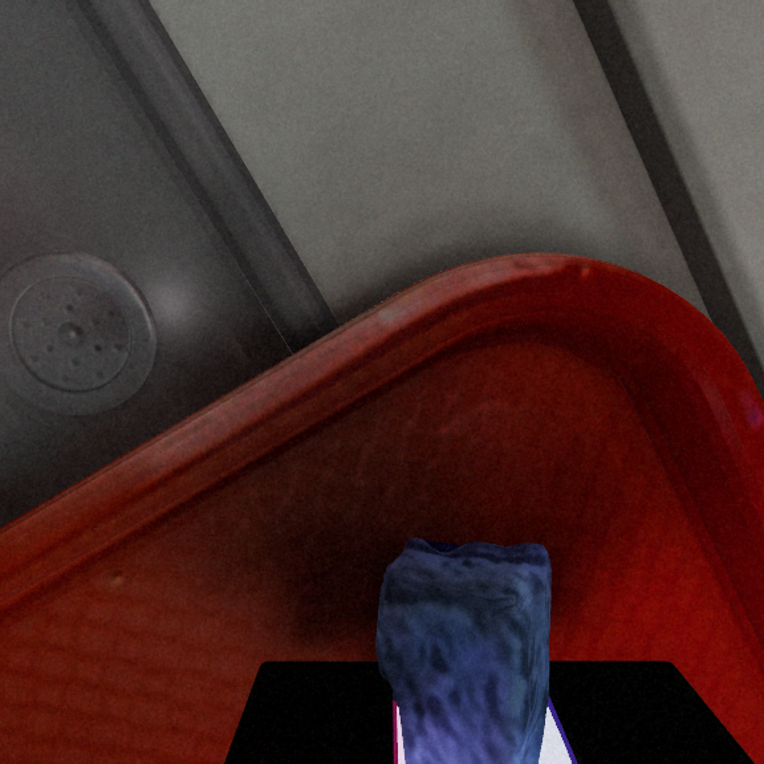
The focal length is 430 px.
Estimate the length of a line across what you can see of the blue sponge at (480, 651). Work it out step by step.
True size ≈ 3.0 cm
Opposite edges: (375, 649), (549, 653)
Apparent size = √((549 − 375)² + (653 − 649)²) = 174 px
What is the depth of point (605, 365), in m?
0.11
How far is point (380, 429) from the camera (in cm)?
10.5
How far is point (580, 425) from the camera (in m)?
0.11
